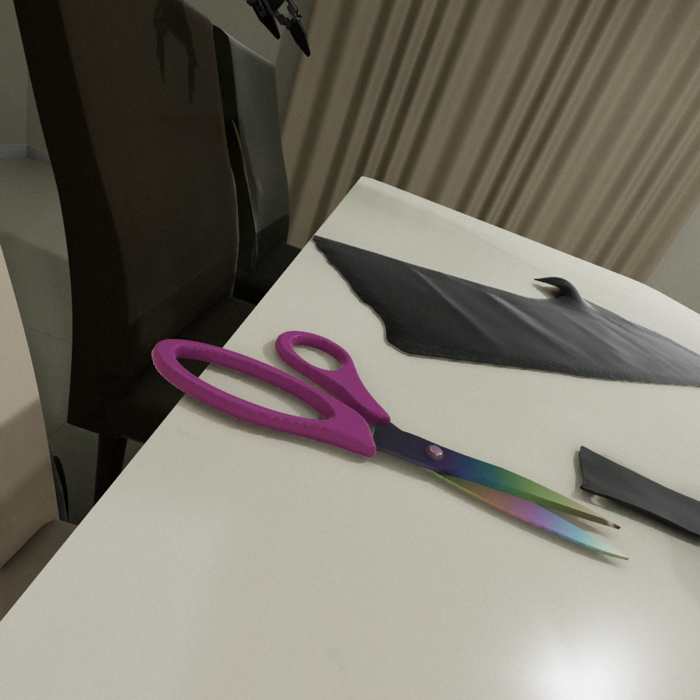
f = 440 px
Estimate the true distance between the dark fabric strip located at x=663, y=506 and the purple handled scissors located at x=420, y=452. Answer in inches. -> 6.1
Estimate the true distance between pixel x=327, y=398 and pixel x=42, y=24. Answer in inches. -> 21.2
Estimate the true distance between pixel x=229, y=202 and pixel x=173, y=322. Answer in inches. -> 12.2
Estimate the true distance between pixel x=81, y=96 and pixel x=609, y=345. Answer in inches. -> 26.6
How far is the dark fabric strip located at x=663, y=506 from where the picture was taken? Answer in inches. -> 9.9
